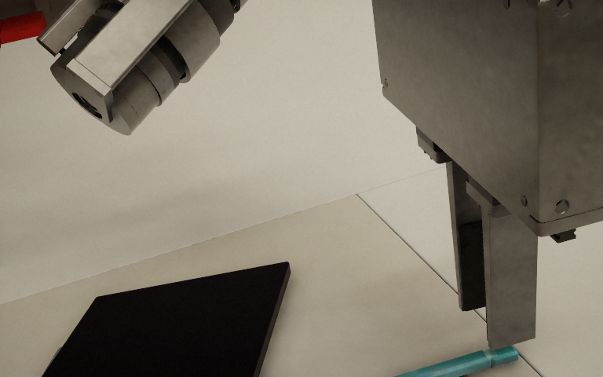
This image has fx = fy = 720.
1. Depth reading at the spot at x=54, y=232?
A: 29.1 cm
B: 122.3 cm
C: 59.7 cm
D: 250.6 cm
C
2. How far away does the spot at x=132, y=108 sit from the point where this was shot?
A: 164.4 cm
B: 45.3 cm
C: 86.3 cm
B
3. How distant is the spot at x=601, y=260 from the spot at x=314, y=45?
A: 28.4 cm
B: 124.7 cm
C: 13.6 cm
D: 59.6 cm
D
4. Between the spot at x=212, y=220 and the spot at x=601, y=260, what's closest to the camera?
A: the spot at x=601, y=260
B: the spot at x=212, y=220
A
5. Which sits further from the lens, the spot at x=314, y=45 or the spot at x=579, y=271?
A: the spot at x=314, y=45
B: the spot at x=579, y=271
A
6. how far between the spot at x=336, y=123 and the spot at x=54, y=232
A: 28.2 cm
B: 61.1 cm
A
